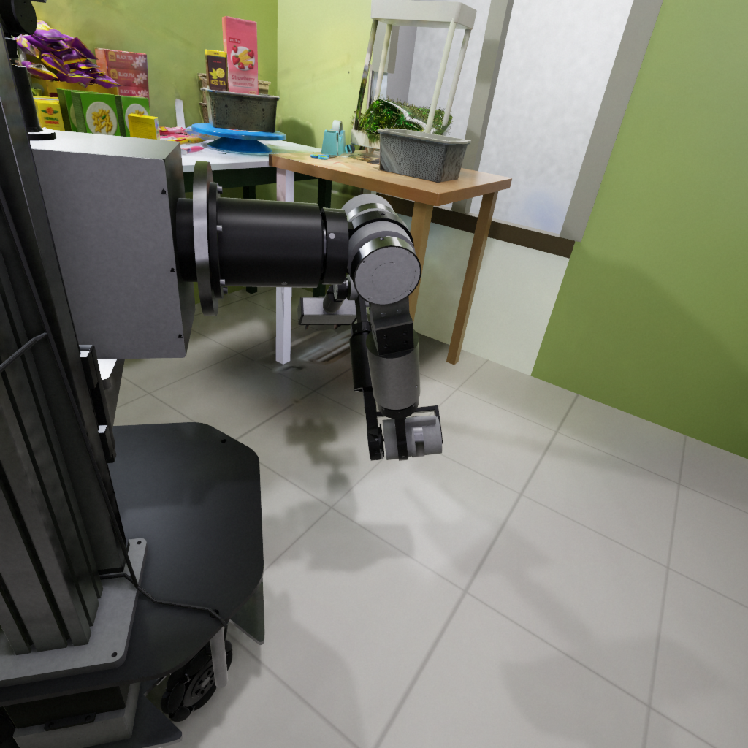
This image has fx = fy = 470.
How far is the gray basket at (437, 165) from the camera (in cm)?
143.8
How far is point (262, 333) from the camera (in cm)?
208.4
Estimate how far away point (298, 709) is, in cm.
85.4
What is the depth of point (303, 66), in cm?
207.3
